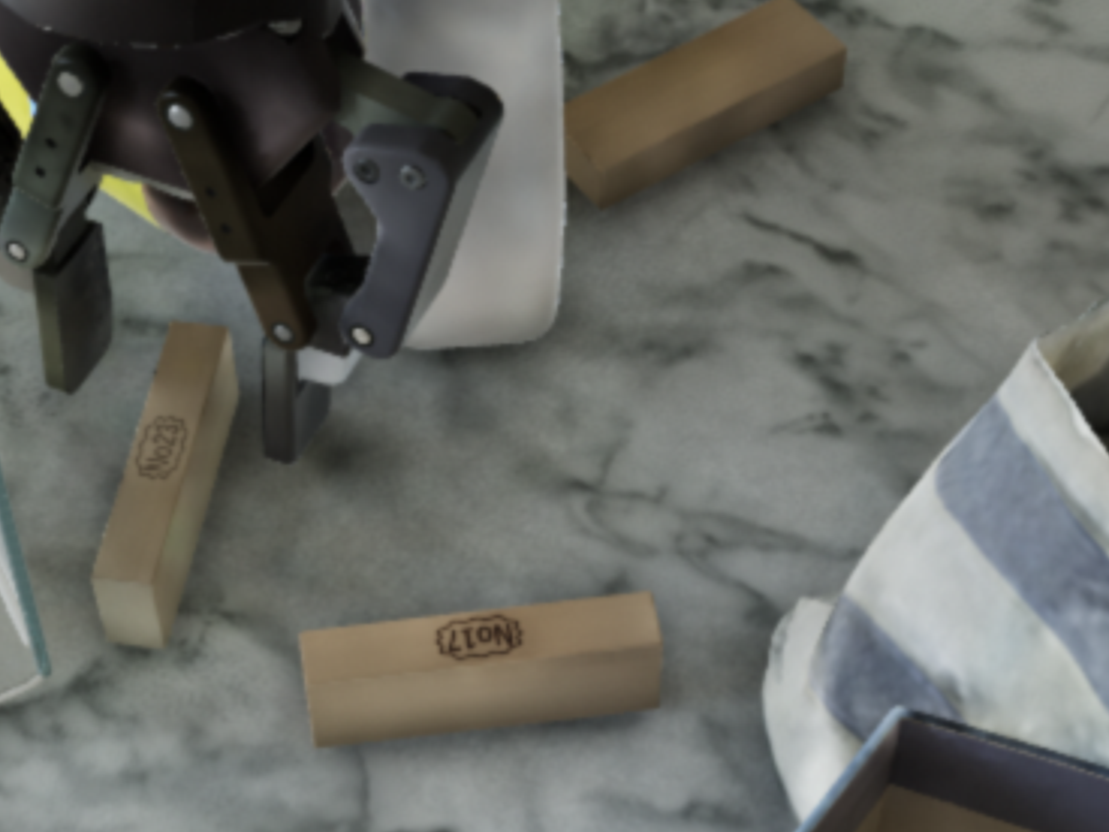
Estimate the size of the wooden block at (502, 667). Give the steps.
Real span ≈ 7.5 cm
Opposite edges: (304, 690), (662, 649)
Span in pixels = √((662 - 304)² + (690 - 649)²) = 360 px
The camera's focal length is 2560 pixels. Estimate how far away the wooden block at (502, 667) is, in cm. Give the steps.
Depth = focal length × real span / span in pixels = 2560 × 7.5 / 360 = 53.3 cm
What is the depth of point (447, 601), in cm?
57.2
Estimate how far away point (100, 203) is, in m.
0.655
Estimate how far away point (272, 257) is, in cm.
52.6
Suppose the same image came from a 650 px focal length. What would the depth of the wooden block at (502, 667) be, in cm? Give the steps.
Depth = focal length × real span / span in pixels = 650 × 7.5 / 360 = 13.5 cm
